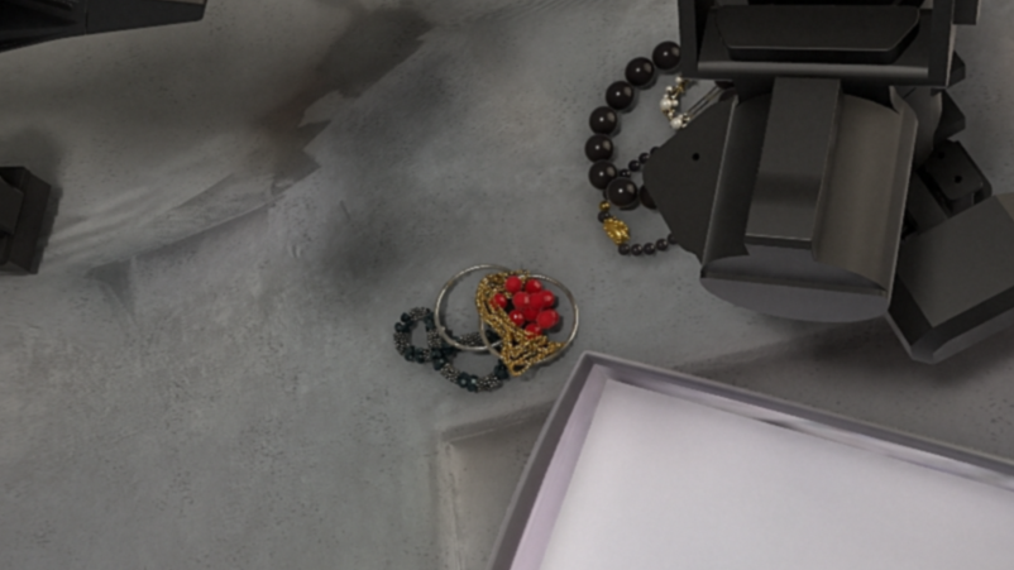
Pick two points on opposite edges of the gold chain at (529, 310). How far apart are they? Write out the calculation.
Actual size ≈ 3.3 cm
Edge pixels: (494, 329), (553, 299)
Apparent size = √((553 − 494)² + (329 − 299)²) = 66 px
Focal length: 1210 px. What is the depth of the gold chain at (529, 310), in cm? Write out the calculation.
Distance = focal length × actual size / apparent size = 1210 × 3.3 / 66 = 60.5 cm
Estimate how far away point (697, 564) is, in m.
0.55
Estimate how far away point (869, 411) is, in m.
0.54
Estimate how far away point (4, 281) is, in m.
0.78
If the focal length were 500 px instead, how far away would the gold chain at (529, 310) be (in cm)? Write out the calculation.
Distance = focal length × actual size / apparent size = 500 × 3.3 / 66 = 25.0 cm
